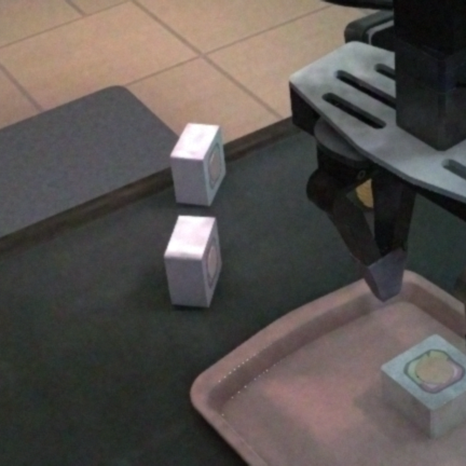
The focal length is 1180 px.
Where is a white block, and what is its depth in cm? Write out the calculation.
Pixel: (196, 273)
Endpoints: (192, 217), (192, 306)
Size in the image = 306 − 217 = 89 px
Real size ≈ 5.0 cm
Distance from the camera = focal length × real size ÷ size in the image = 1180 × 5.0 ÷ 89 = 66.3 cm
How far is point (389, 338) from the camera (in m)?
0.618
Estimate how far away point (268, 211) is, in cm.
71.8
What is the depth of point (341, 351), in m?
0.616
